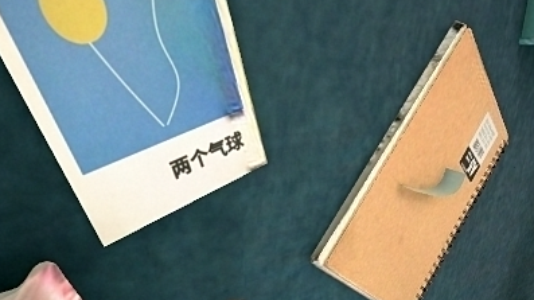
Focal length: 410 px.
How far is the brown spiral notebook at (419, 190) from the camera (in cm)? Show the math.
True span ≈ 21.4 cm
Edge pixels: (357, 292), (488, 79)
Apparent span = √((488 - 357)² + (292 - 79)²) = 250 px
Depth = focal length × true span / apparent span = 410 × 21.4 / 250 = 35.1 cm
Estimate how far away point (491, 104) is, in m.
0.368
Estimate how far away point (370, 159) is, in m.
0.294
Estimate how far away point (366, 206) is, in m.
0.294
